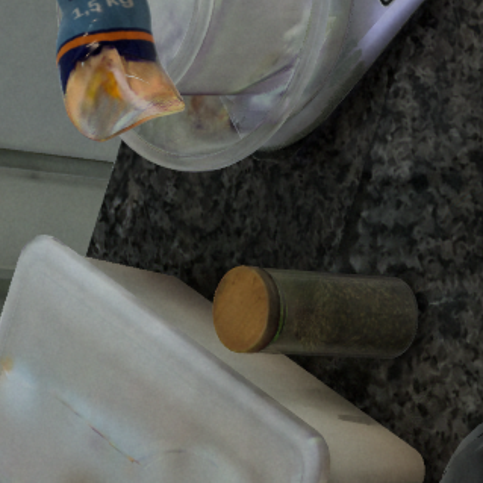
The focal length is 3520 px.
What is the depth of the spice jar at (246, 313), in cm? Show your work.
Physical size ≈ 5.3 cm
Edges: (246, 266), (246, 352)
Size in pixels = 352 - 266 = 86 px
Depth = focal length * physical size / size in pixels = 3520 * 5.3 / 86 = 216.9 cm
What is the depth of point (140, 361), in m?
2.253
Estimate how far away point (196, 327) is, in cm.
229.7
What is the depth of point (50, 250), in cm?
233.2
